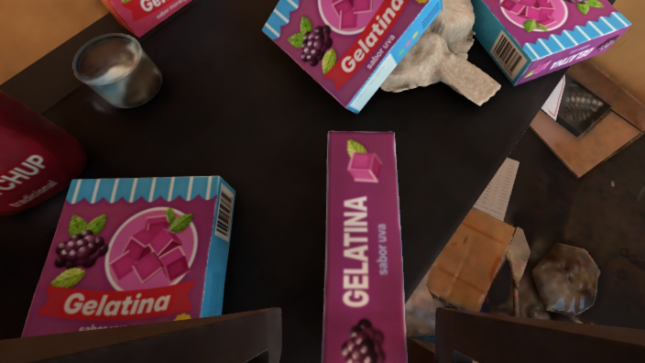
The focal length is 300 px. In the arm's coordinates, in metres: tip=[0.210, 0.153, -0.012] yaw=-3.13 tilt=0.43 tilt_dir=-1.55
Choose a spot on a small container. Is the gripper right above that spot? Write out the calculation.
Small container: pixel (104, 60)
Where the gripper would land: (355, 318)
Offset right in the picture: about -0.177 m
Offset up in the picture: about 0.169 m
Picture right, in the arm's axes = (cos(yaw), sin(yaw)) = (cos(-3.13), sin(-3.13)) = (-1.000, -0.012)
Picture up, in the arm's axes = (-sin(yaw), cos(yaw)) = (0.012, -1.000)
Move = offset right * picture right + offset up * picture up = -0.177 * (-1.000, -0.012) + 0.169 * (0.012, -1.000) = (0.179, -0.167) m
Target = tip + move = (0.210, 0.153) + (0.179, -0.167) = (0.389, -0.014) m
Length of the move = sqrt(0.179^2 + (-0.167)^2) = 0.245 m
Lined up (within 0.02 m)? 0.245 >= 0.02, so no
